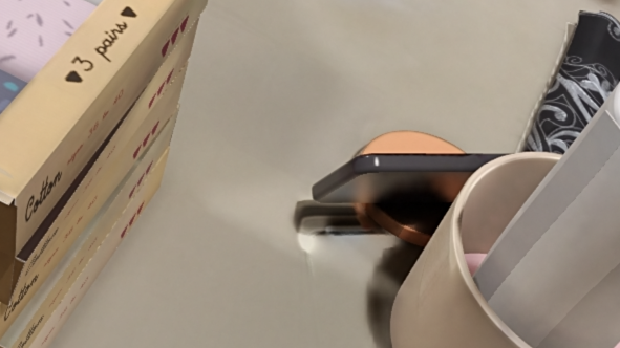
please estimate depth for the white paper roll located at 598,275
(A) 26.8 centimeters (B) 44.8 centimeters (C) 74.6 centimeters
B
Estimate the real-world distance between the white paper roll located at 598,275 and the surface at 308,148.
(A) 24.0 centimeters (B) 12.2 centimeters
A
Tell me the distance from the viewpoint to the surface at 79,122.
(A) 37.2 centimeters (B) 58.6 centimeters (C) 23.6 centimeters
A
